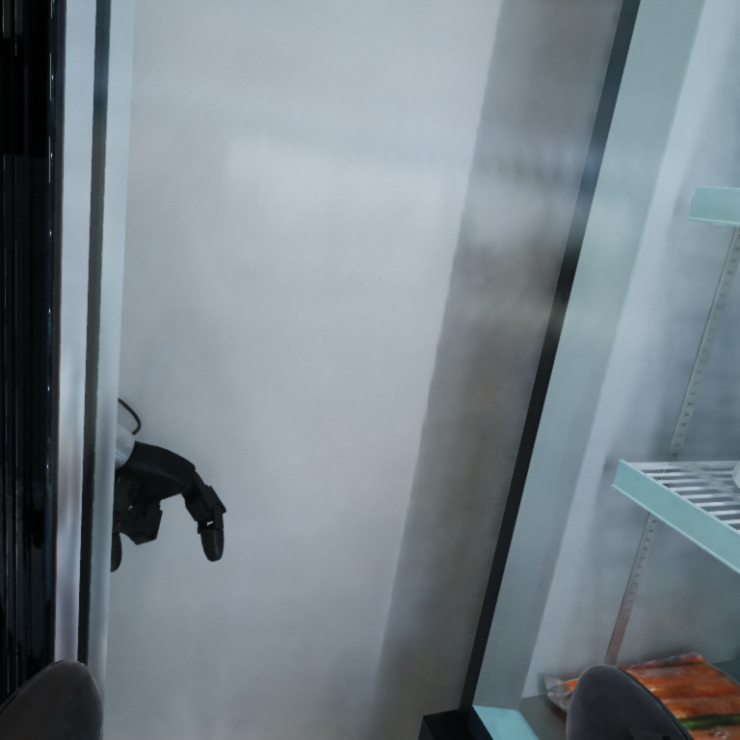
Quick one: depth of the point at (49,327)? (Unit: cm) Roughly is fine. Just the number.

30

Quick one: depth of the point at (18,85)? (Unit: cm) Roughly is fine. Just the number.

28

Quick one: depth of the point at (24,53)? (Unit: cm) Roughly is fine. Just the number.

27

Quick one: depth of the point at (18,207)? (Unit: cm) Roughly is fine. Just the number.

29

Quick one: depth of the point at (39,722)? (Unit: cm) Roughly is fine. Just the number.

12

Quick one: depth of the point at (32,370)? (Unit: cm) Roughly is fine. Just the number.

31

